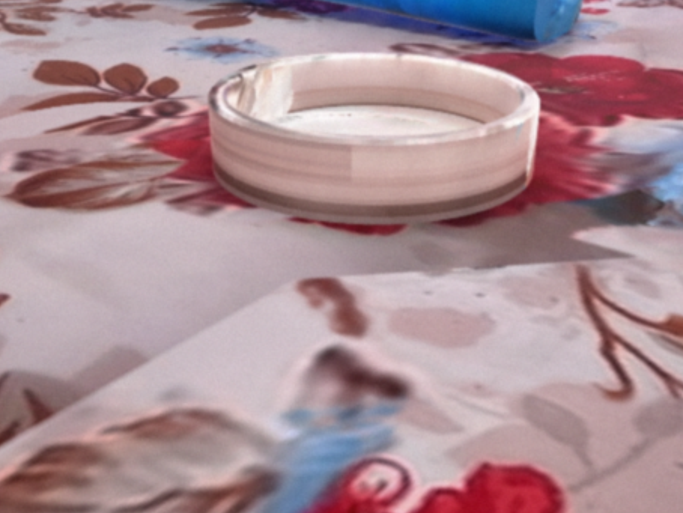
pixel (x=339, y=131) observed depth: 16.9cm
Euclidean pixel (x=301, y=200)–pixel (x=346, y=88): 5.6cm
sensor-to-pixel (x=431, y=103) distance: 18.2cm
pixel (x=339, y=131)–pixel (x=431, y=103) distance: 2.5cm
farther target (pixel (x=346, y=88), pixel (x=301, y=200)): pixel (x=346, y=88)
